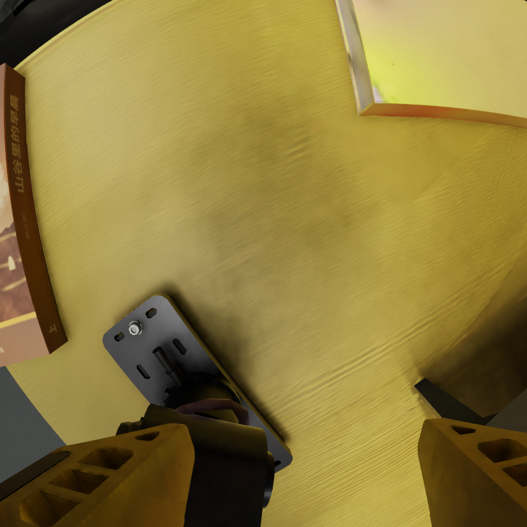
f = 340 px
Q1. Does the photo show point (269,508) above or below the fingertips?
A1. In the photo, point (269,508) is below the fingertips.

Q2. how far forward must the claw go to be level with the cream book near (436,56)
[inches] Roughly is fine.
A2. 9 in in the pointing direction.

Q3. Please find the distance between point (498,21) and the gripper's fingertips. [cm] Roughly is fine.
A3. Around 43 cm to point (498,21).

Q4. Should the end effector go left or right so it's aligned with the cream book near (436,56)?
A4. Pretty sure it's right.

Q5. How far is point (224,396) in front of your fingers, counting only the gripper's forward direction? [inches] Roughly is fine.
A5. About 5 in.

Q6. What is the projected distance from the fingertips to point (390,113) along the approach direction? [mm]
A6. Around 245 mm forward.

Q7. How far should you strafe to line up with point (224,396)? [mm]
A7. Something like 61 mm left.

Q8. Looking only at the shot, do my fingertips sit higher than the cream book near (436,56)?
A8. No.

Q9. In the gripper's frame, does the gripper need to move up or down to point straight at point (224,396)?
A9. The gripper should go down.

